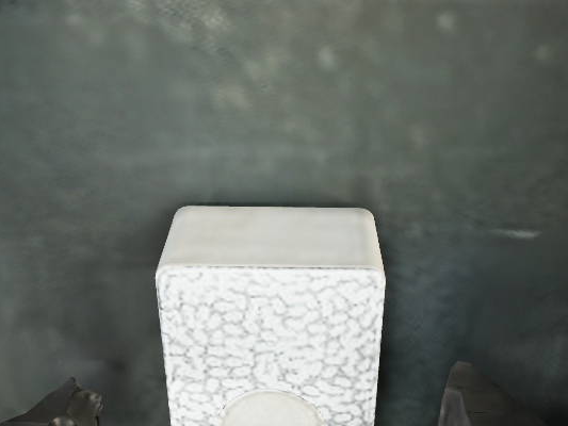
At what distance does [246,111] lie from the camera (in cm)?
12.3

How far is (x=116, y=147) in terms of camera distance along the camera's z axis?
0.415ft

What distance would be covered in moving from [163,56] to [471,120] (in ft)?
0.174

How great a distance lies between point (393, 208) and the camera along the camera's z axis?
131 mm

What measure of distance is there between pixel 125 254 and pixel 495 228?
7.0cm

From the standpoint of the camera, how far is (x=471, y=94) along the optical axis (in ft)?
0.395

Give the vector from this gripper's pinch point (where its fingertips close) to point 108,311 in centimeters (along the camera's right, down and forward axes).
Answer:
(-3.3, -1.7, 0.3)

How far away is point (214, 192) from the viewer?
13.0 cm

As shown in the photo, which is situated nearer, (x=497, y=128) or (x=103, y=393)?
(x=497, y=128)

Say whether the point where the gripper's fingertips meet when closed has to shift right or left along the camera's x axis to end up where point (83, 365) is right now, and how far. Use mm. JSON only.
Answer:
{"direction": "left", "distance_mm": 39}

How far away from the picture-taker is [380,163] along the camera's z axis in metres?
0.127

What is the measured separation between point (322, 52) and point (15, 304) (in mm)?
78

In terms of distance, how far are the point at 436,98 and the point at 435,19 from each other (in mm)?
13

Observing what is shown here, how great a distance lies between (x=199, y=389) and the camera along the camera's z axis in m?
0.125

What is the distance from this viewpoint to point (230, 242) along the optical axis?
11.9 cm

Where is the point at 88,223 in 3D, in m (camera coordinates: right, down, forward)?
(-0.036, 0.002, 0.134)

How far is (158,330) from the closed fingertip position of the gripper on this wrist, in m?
0.027

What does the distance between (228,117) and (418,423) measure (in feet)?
0.265

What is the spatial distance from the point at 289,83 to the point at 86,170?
0.040m

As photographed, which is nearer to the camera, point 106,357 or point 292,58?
point 292,58

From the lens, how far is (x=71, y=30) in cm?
11.7

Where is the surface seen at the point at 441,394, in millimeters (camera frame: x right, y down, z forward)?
(34, 39, 153)

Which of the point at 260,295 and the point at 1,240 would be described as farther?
the point at 1,240

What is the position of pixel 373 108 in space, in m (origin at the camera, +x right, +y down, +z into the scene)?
(0.015, -0.018, 0.122)
